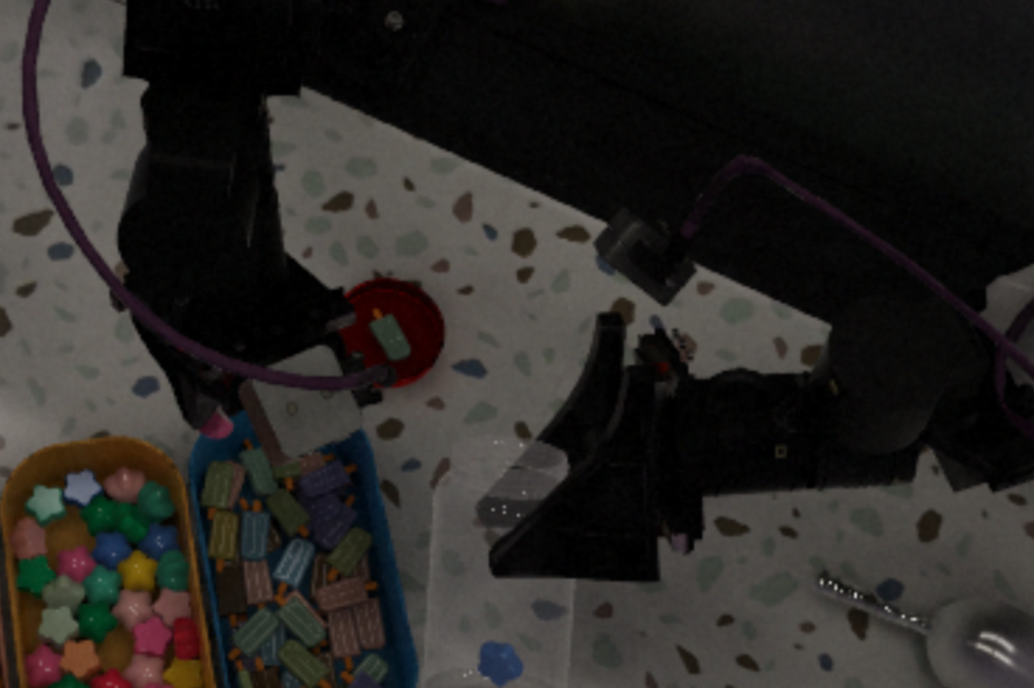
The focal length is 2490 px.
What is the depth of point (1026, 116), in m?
1.509
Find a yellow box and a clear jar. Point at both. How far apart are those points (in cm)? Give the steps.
Yellow box: pixel (18, 490), depth ≈ 136.7 cm
Clear jar: pixel (504, 658), depth ≈ 119.5 cm
Difference in the image plane ≈ 24.7 cm
Depth difference = 136.7 - 119.5 = 17.2 cm
Total distance = √(difference in the image plane² + depth difference²) = √(24.7² + 17.2²) = 30.1 cm
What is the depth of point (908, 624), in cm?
133.9
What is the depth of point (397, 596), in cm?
131.6
